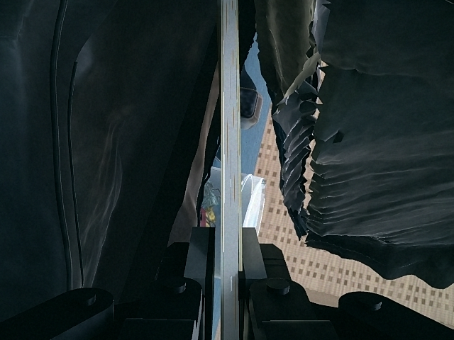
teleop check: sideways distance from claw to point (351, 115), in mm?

41 to the right

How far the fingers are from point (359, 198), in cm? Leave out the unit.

11.0

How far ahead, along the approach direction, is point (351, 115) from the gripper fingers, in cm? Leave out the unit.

2.6

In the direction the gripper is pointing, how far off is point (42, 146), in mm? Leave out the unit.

8

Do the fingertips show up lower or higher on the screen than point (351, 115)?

lower

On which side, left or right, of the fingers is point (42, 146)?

left

